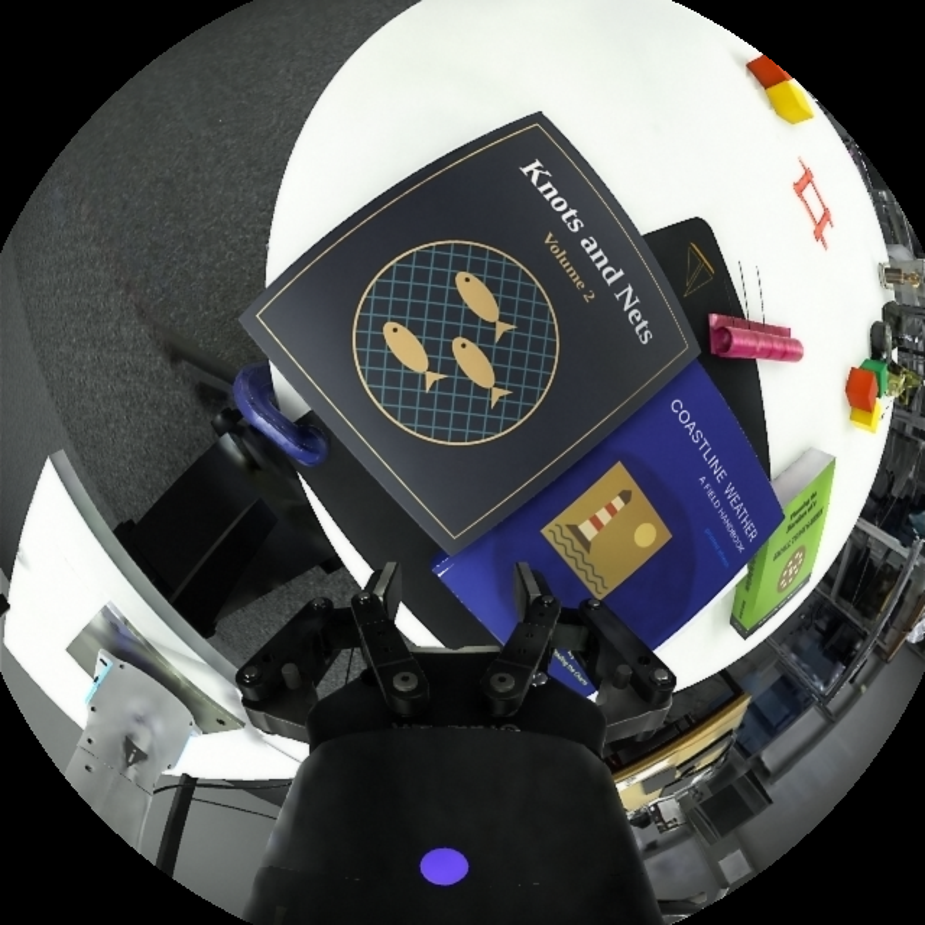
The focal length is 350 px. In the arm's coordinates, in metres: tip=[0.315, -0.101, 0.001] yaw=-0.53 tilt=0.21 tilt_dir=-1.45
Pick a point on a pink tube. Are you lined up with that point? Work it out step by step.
Pink tube: pixel (721, 331)
Going straight down, the gripper lands at: (449, 531)
Gap right in the image: about 0.249 m
Gap up in the image: about 0.152 m
Image right, in the arm's axes = (cos(yaw), sin(yaw)) = (cos(-0.53), sin(-0.53)) = (0.863, -0.506)
Image up, in the arm's axes = (-sin(yaw), cos(yaw)) = (0.506, 0.863)
Move = gap right * image right + gap up * image up = 0.249 * (0.863, -0.506) + 0.152 * (0.506, 0.863) = (0.292, 0.005) m
Goal = tip + move = (0.315, -0.101) + (0.292, 0.005) = (0.607, -0.096) m
Length of the move = sqrt(0.292^2 + 0.005^2) = 0.292 m
Lined up (within 0.02 m)? 0.292 >= 0.02, so no
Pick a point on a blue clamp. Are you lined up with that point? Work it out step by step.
Blue clamp: pixel (257, 393)
Going straight down, the gripper lands at: (449, 531)
Gap right in the image: about -0.138 m
Gap up in the image: about 0.092 m
Image right, in the arm's axes = (cos(yaw), sin(yaw)) = (cos(-0.53), sin(-0.53)) = (0.863, -0.506)
Image up, in the arm's axes = (-sin(yaw), cos(yaw)) = (0.506, 0.863)
Move = gap right * image right + gap up * image up = -0.138 * (0.863, -0.506) + 0.092 * (0.506, 0.863) = (-0.073, 0.149) m
Goal = tip + move = (0.315, -0.101) + (-0.073, 0.149) = (0.242, 0.048) m
Length of the move = sqrt((-0.073)^2 + 0.149^2) = 0.166 m
Lined up (within 0.02 m)? 0.166 >= 0.02, so no
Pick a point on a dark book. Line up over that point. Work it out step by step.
Dark book: pixel (422, 349)
Going straight down, the gripper lands at: (449, 531)
Gap right in the image: about -0.014 m
Gap up in the image: about 0.116 m
Image right, in the arm's axes = (cos(yaw), sin(yaw)) = (cos(-0.53), sin(-0.53)) = (0.863, -0.506)
Image up, in the arm's axes = (-sin(yaw), cos(yaw)) = (0.506, 0.863)
Move = gap right * image right + gap up * image up = -0.014 * (0.863, -0.506) + 0.116 * (0.506, 0.863) = (0.047, 0.107) m
Goal = tip + move = (0.315, -0.101) + (0.047, 0.107) = (0.362, 0.006) m
Length of the move = sqrt(0.047^2 + 0.107^2) = 0.117 m
Lined up before the move (within 0.02 m)? 0.117 >= 0.02, so no
